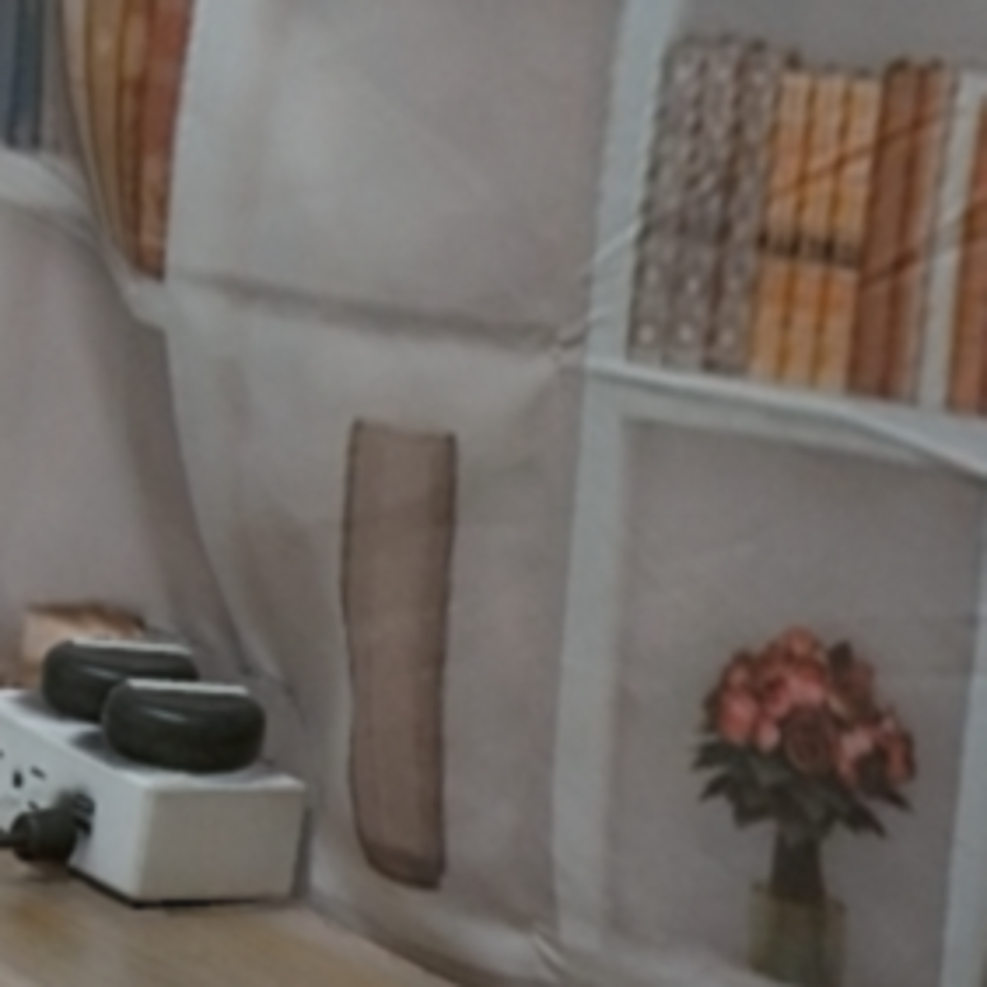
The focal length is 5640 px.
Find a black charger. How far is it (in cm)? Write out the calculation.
Location: (208, 722)
Edges: (102, 726), (265, 726)
Size in the image = 265 - 102 = 163 px
Physical size ~ 5.9 cm
Depth = focal length * physical size / size in the image = 5640 * 5.9 / 163 = 204.1 cm
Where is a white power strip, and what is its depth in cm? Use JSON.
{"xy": [194, 820], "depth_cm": 204.2}
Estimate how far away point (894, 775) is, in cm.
178.9
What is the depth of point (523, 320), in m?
1.918
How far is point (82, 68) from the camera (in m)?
2.089
